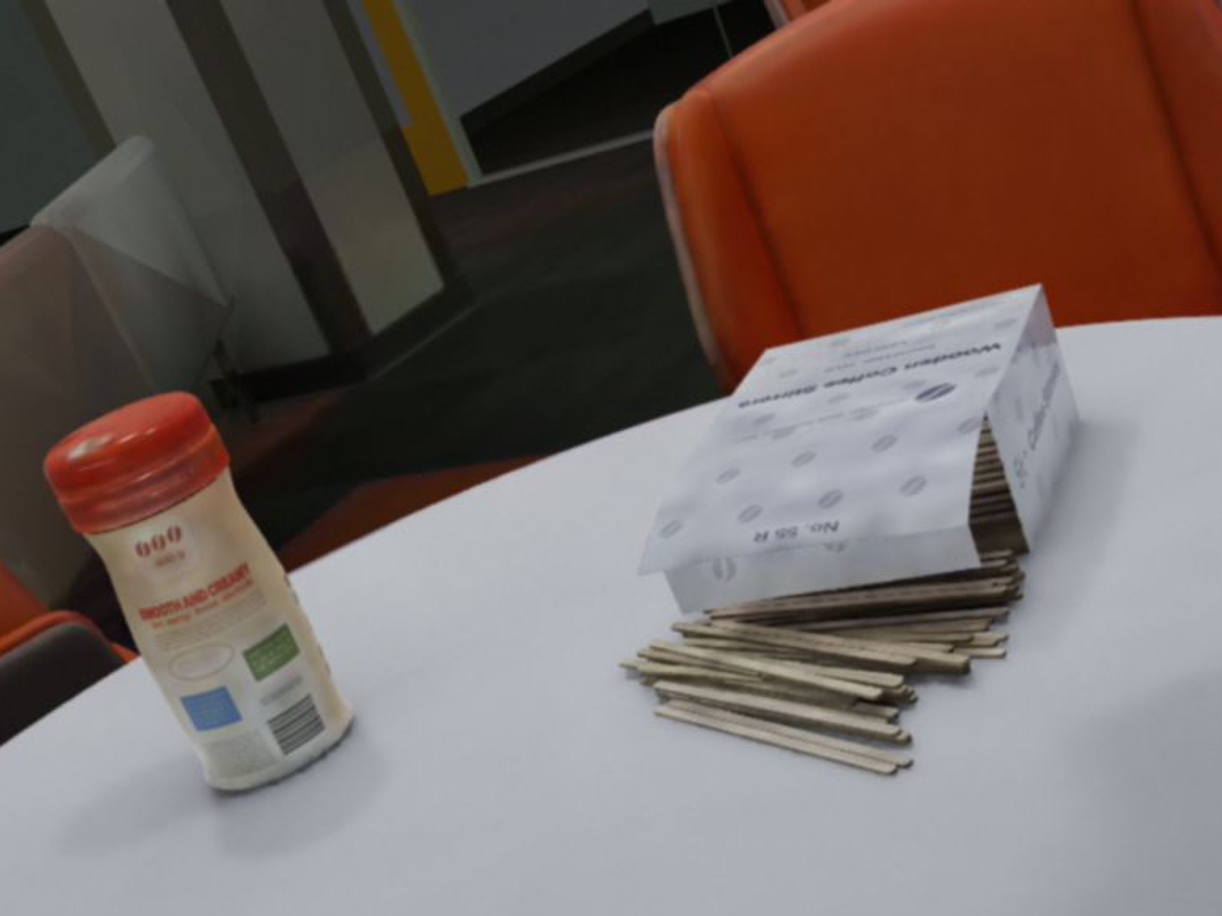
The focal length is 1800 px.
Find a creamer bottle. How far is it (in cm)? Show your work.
Pixel: (210, 601)
Edge pixels: (162, 510), (291, 771)
Apparent span = √((291 - 162)² + (771 - 510)²) = 291 px
Physical span ≈ 13.5 cm
Depth = focal length × physical span / apparent span = 1800 × 13.5 / 291 = 83.5 cm
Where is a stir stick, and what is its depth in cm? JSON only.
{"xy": [861, 763], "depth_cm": 65.4}
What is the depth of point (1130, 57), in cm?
165.4
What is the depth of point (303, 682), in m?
0.824
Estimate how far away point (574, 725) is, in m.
0.770
